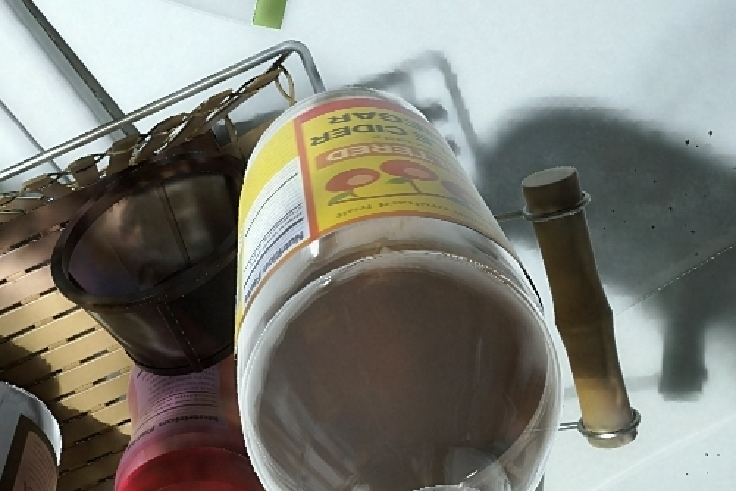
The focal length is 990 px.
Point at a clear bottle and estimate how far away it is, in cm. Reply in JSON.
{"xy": [453, 346], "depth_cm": 17.0}
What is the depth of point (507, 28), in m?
0.432
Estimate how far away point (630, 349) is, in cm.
48.7
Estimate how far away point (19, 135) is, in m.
0.442
